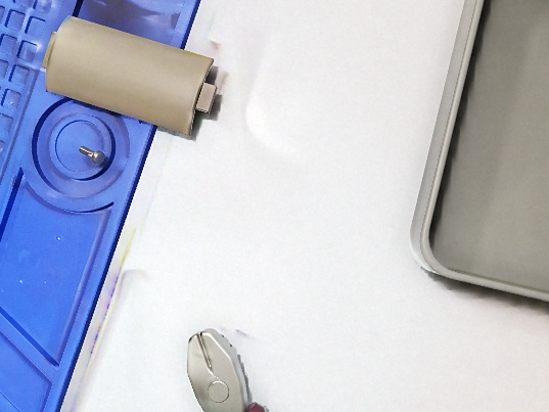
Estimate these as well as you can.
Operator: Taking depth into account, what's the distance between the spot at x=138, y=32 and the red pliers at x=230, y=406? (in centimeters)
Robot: Around 14.5 centimeters.
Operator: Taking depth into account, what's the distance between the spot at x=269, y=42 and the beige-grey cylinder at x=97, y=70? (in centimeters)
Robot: Around 6.4 centimeters.
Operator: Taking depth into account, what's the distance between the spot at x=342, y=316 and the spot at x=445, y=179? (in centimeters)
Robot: Around 6.2 centimeters.
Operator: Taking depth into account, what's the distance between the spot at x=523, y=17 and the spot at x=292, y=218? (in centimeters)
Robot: Around 10.9 centimeters.
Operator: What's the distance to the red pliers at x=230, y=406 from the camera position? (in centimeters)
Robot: 16.8 centimeters from the camera.
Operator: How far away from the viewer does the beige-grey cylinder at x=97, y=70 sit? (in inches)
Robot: The depth is 7.1 inches.
